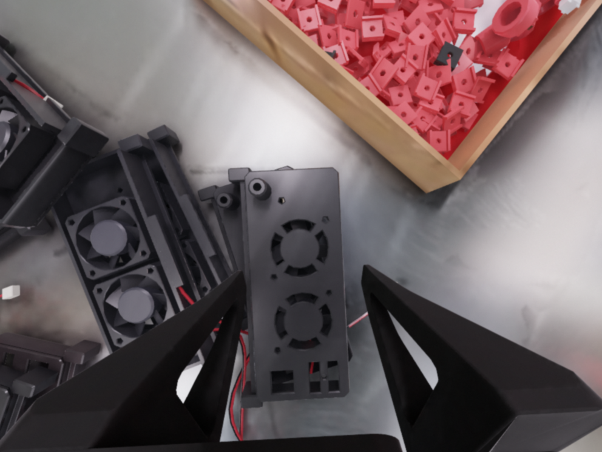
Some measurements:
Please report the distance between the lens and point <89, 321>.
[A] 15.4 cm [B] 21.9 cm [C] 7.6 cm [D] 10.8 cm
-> A
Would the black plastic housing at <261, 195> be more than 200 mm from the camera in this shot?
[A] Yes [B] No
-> B
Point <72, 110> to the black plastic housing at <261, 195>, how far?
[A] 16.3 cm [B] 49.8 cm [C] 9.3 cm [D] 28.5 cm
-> A
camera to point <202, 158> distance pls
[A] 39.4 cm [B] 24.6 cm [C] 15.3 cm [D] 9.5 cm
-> C
